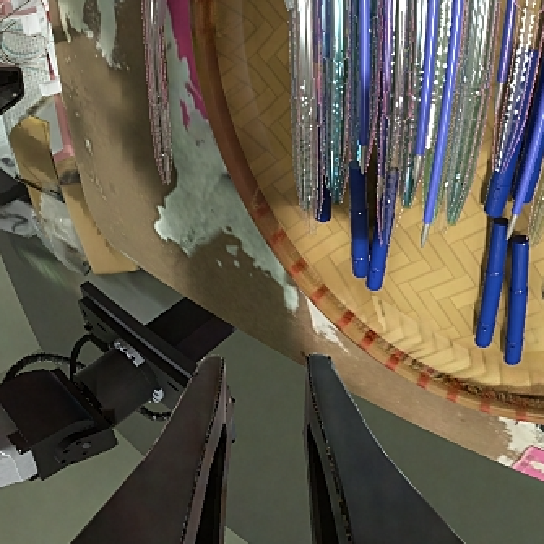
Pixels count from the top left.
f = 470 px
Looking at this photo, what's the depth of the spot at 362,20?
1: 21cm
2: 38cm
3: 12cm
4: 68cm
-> 3: 12cm
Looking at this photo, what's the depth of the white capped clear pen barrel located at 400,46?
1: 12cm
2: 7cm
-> 1: 12cm
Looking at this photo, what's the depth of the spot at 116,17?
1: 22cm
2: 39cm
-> 1: 22cm
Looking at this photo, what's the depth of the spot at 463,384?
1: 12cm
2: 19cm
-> 2: 19cm
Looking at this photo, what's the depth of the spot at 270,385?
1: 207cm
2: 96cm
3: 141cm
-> 2: 96cm
